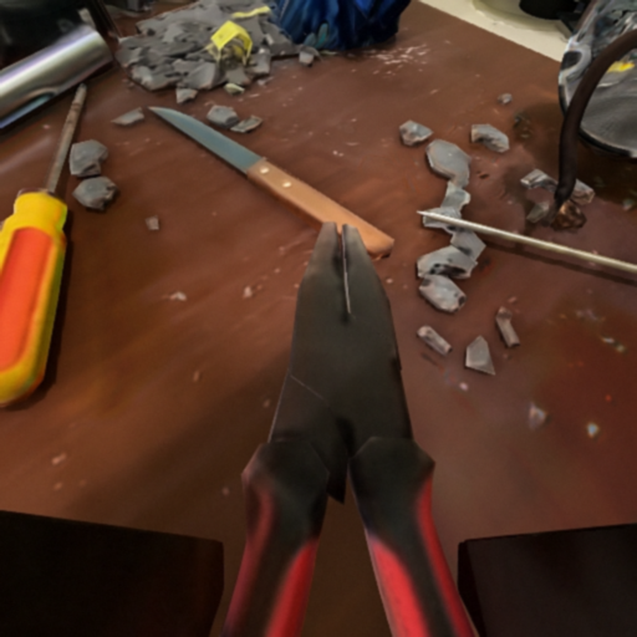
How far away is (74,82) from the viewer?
0.253 metres

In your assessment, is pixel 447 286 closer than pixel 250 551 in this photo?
No

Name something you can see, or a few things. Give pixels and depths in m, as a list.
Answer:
- wooden handled kitchen knife [251, 163]: 0.208 m
- gray shard [92, 149]: 0.209 m
- yellow orange handled screwdriver [37, 292]: 0.145 m
- red black pliers [353, 345]: 0.079 m
- silver metal pipe [81, 56]: 0.247 m

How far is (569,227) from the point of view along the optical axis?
0.187 metres

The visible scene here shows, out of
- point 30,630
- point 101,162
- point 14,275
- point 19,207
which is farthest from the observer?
point 101,162

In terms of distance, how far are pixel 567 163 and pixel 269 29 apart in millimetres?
297

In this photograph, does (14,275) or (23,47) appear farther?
(23,47)

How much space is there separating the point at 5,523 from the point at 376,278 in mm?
84

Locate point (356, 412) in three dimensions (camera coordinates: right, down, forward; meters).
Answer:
(0.009, 0.023, 0.072)

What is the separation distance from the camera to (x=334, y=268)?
0.090 metres

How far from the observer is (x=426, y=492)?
0.063m

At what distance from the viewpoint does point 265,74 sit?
10.51 inches

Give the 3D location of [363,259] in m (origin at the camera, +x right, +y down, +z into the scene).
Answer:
(0.014, -0.019, 0.092)

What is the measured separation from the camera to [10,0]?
0.744ft

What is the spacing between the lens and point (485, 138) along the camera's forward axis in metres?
0.224

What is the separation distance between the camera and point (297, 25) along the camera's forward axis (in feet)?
0.873

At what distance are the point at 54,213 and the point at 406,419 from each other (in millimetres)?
225
